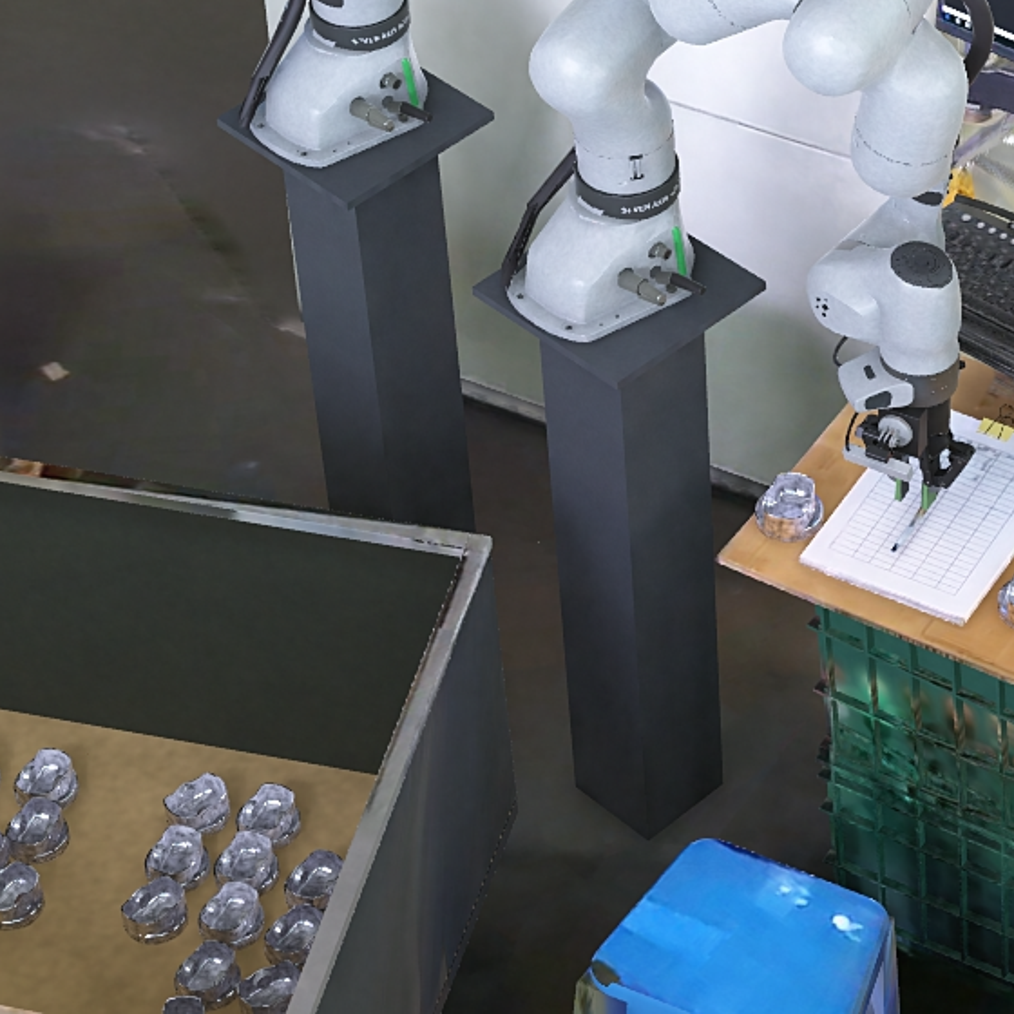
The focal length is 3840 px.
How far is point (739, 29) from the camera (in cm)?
404.6
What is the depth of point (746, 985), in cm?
412.9
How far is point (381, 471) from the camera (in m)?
4.927
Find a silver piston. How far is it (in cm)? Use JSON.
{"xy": [774, 509], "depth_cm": 445.6}
